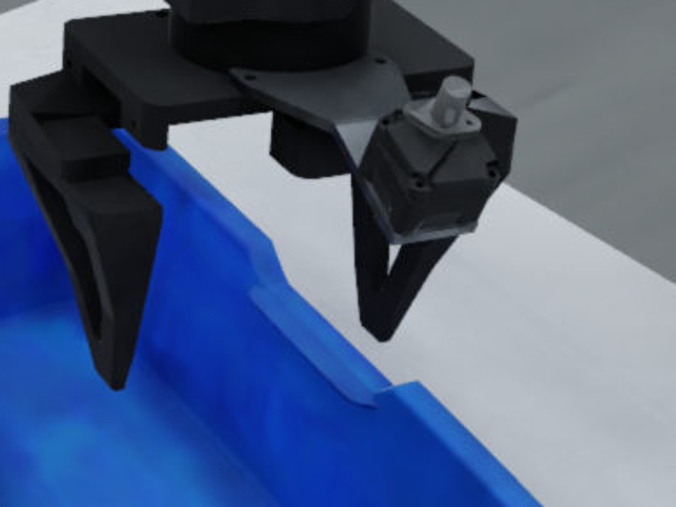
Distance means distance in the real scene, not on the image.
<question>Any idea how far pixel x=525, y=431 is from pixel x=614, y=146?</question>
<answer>163.8 centimeters</answer>
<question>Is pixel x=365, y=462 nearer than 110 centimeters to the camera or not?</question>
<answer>Yes</answer>
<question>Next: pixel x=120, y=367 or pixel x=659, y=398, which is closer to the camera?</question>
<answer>Pixel x=120, y=367</answer>
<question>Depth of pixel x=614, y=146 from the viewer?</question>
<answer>253.6 centimeters</answer>
